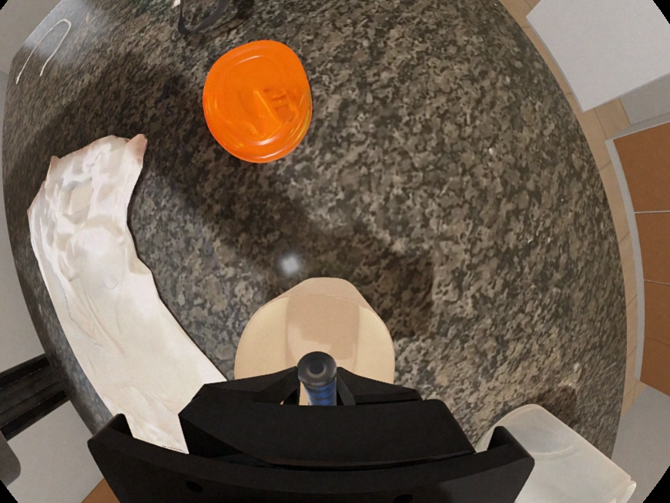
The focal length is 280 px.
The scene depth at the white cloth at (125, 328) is 233mm.
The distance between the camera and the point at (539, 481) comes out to 139mm.
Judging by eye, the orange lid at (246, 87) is 217mm from the camera.
